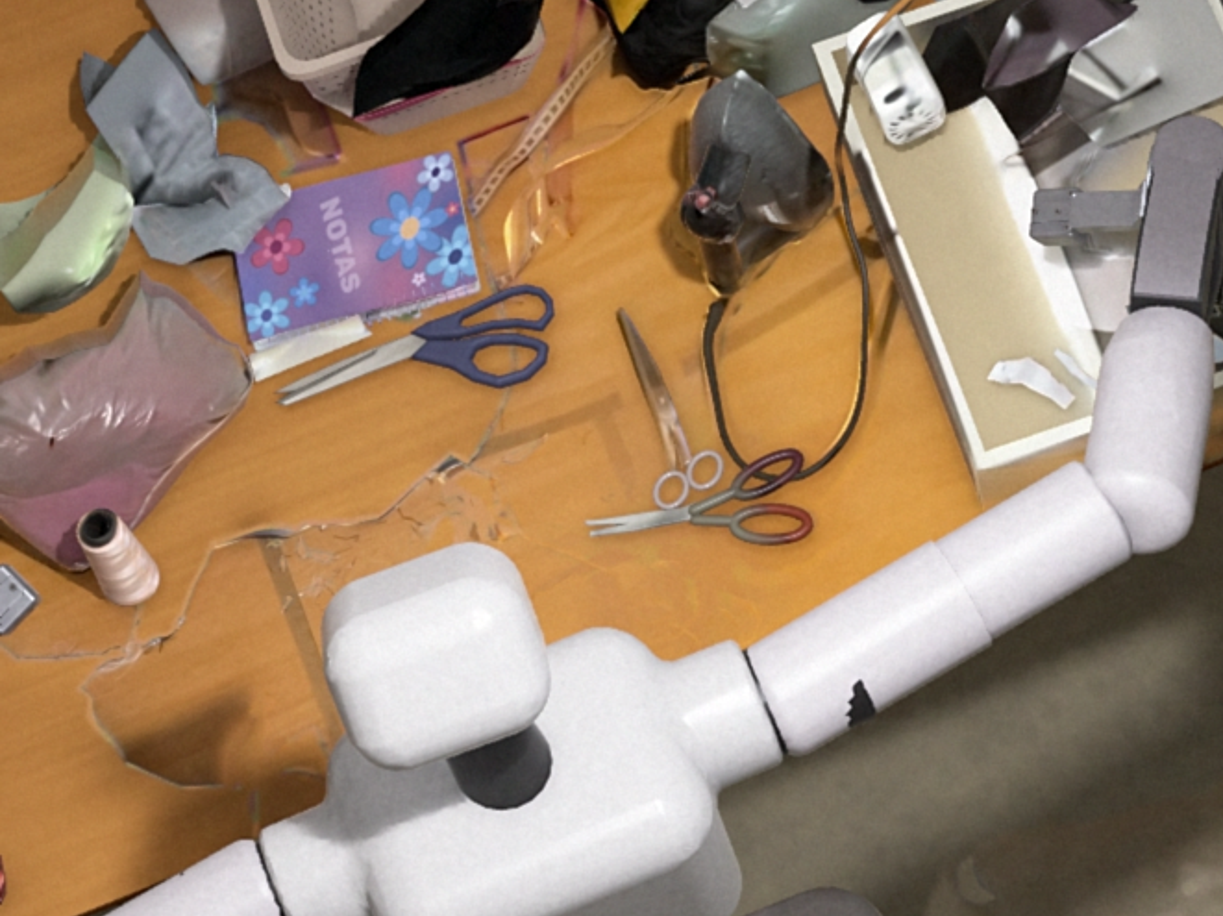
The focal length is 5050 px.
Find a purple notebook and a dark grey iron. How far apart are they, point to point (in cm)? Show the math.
Purple notebook: pixel (350, 256), depth ≈ 438.6 cm
Dark grey iron: pixel (772, 206), depth ≈ 425.1 cm
Offset across the image ≈ 36.6 cm
Depth offset = 438.6 − 425.1 = 13.5 cm
Total distance = √(offset across the image² + depth offset²) = √(36.6² + 13.5²) = 39.0 cm
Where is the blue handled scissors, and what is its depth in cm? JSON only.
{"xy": [428, 339], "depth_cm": 435.9}
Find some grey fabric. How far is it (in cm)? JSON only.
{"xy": [180, 163], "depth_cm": 442.5}
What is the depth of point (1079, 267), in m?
4.295
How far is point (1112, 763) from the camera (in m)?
4.949
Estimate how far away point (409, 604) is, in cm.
349.3
